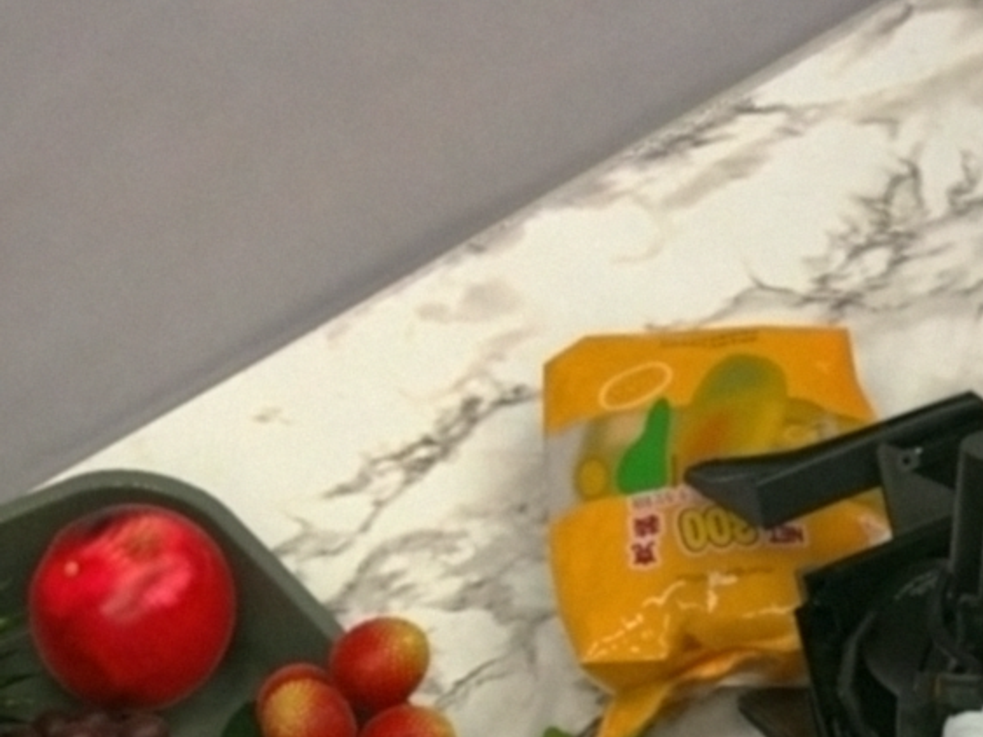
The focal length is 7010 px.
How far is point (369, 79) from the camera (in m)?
2.90
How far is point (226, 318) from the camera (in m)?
2.95
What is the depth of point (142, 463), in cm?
293.4
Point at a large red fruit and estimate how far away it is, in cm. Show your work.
Location: (119, 648)
Endpoints: (132, 505), (132, 714)
Apparent size = 714 − 505 = 209 px
True size ≈ 8.4 cm
Depth = focal length × true size ÷ apparent size = 7010 × 8.4 ÷ 209 = 281.7 cm
